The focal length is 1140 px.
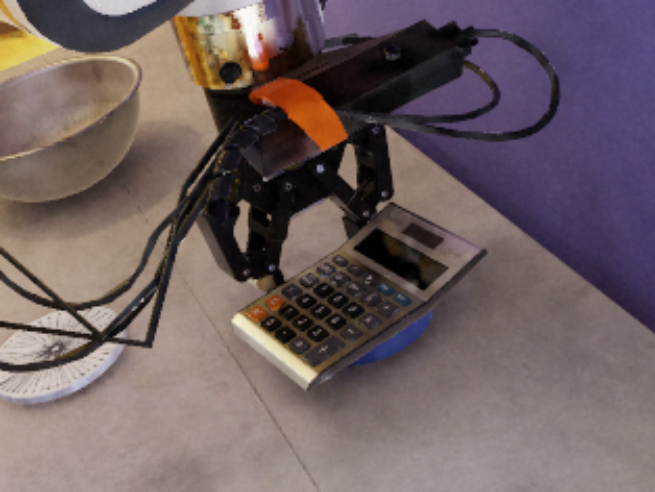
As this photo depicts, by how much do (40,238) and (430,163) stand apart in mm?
346

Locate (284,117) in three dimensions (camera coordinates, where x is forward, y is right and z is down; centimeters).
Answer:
(61.9, -2.3, -6.9)

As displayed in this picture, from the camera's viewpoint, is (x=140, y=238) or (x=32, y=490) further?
(x=140, y=238)

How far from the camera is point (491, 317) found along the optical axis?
739 millimetres

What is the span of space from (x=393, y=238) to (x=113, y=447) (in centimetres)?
22.8

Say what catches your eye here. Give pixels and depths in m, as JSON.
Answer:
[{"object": "silver bowl", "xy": [26, 161], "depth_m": 0.973}, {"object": "calculator", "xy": [336, 301], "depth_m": 0.727}]

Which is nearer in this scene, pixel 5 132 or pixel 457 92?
pixel 457 92

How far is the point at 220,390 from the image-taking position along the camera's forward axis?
0.75 metres

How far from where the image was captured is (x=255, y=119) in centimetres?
61.2

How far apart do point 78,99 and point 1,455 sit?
1.560ft

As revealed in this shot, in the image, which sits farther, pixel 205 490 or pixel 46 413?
pixel 46 413

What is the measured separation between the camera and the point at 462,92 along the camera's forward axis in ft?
2.85

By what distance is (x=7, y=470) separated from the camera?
73.9 cm

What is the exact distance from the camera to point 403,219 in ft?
2.53

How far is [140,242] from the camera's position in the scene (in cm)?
94.3

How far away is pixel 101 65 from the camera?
1.11 meters

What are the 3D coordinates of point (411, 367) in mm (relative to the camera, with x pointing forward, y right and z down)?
(718, 53, 77)

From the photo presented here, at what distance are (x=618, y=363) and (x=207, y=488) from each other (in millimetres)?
255
